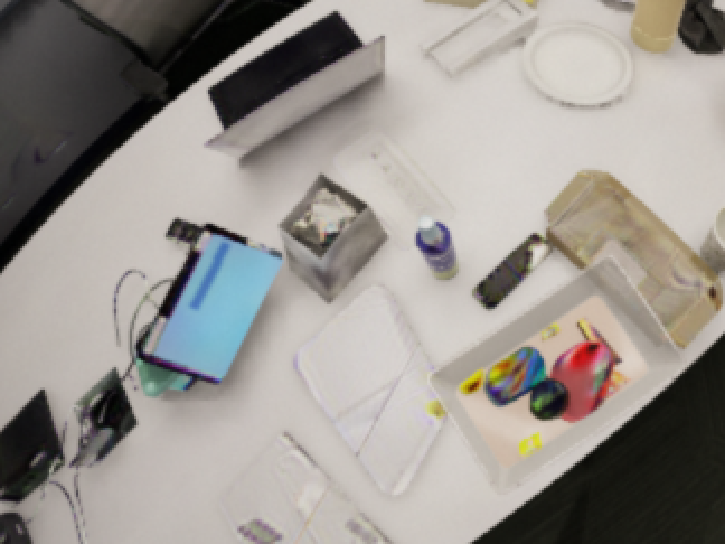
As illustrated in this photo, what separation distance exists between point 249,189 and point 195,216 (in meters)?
0.130

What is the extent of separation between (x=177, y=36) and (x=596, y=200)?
1.570 metres

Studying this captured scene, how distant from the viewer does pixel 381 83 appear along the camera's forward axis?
1037 mm

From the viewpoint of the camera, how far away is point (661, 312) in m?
0.706

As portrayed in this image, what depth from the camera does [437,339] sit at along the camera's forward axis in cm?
84.7

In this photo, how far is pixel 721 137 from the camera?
81.3 cm

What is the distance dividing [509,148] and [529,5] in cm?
34.1

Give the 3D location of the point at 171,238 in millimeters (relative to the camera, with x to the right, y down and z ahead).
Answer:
(-390, -78, 1038)

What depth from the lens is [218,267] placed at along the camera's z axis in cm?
82.5

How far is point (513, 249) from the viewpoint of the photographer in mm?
857

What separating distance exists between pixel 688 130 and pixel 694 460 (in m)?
1.002

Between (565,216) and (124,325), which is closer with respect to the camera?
(565,216)

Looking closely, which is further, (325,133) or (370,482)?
(325,133)

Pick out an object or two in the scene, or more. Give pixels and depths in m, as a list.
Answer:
- plastic bin [643, 352]: 0.733 m
- tablet [218, 263]: 0.825 m

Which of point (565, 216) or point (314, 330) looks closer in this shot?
point (565, 216)

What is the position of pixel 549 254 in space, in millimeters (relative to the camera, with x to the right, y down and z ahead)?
(305, -36, 832)

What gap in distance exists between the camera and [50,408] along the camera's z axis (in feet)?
3.431

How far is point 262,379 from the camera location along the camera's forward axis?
911 millimetres
